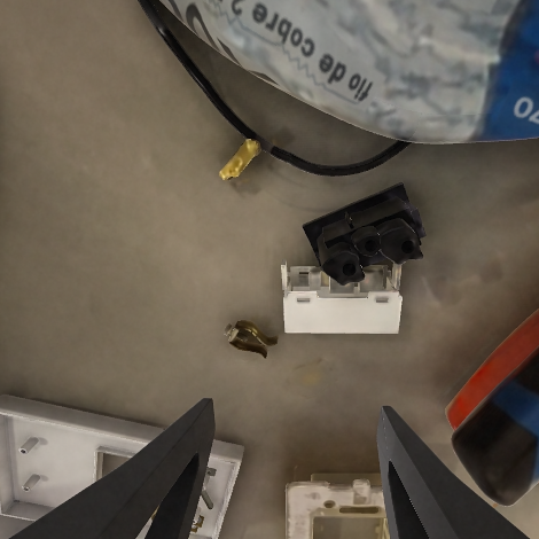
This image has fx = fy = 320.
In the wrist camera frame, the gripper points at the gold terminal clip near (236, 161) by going up.
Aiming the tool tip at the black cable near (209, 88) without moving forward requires 2.9 cm left and 9.8 cm up.
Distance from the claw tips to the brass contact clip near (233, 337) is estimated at 4.8 cm.
